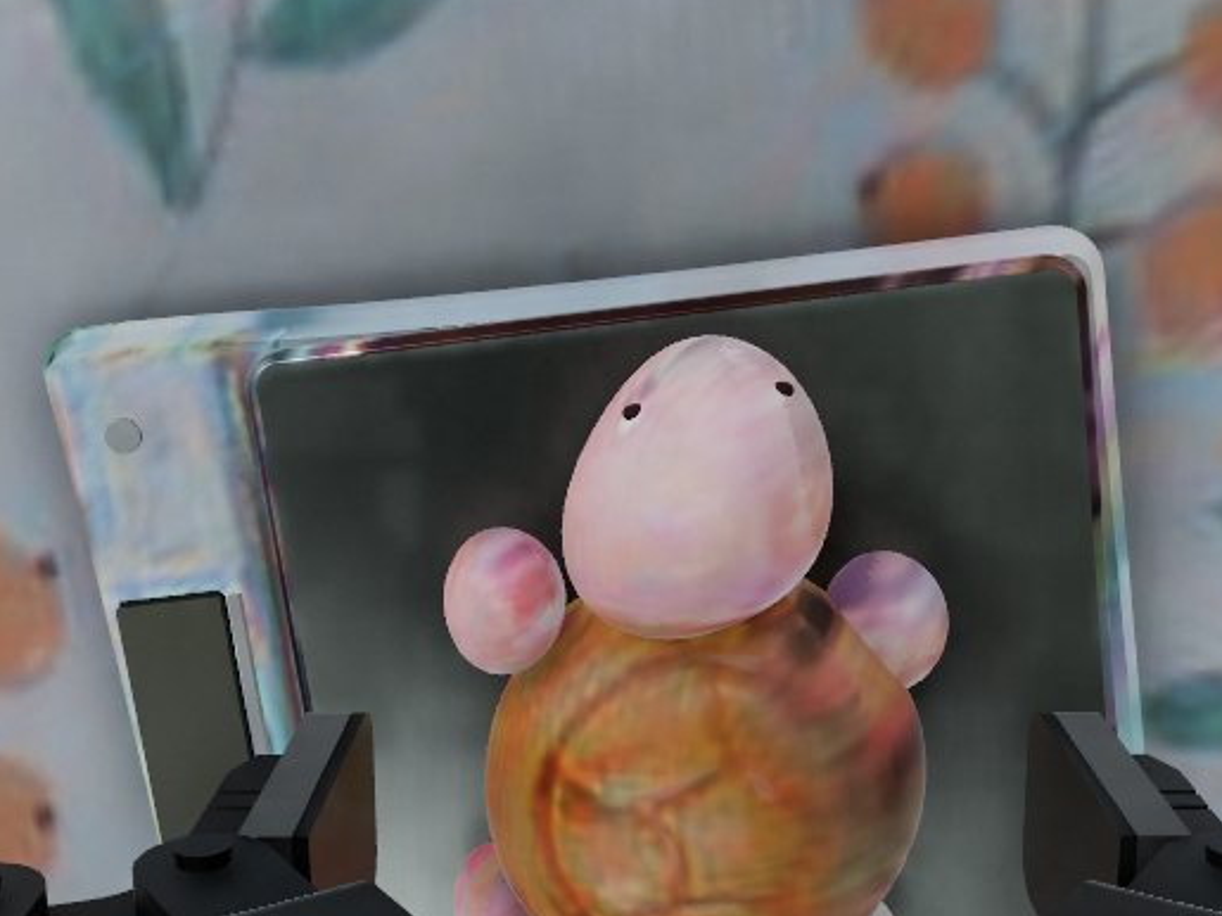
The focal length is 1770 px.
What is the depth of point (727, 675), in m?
0.185
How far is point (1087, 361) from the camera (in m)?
0.204
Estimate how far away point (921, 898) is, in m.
0.218
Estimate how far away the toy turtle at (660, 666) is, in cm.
20.0
